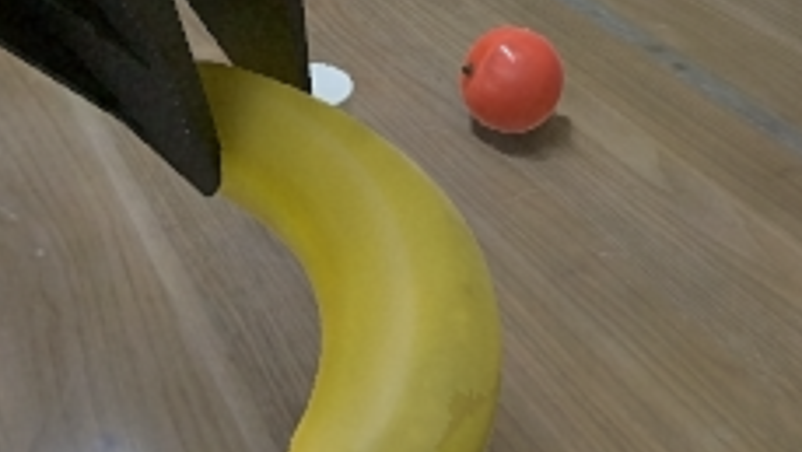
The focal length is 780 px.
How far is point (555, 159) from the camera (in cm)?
44.0
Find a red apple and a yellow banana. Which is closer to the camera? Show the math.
Red apple: pixel (513, 99), depth ≈ 41.9 cm
Yellow banana: pixel (365, 446), depth ≈ 12.7 cm
Depths: 12.7 < 41.9
Closer: yellow banana
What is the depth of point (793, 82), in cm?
50.9
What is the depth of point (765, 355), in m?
0.34
